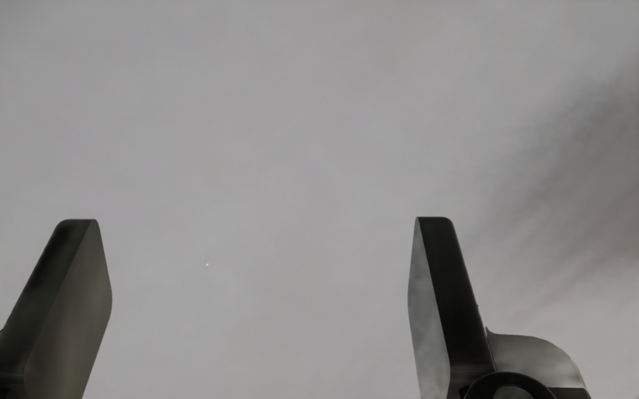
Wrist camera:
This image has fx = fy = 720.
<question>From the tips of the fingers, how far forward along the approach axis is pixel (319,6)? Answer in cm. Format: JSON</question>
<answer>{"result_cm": 8.6}</answer>
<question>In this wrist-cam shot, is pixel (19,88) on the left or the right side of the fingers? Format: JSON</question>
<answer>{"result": "left"}</answer>
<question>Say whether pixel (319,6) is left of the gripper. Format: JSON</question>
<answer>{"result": false}</answer>
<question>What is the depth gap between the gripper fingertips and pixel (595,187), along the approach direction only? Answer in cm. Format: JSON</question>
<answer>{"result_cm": 12.4}</answer>
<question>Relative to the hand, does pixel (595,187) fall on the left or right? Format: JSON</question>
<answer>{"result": "right"}</answer>
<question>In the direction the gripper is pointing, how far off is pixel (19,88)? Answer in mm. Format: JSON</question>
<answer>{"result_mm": 64}</answer>
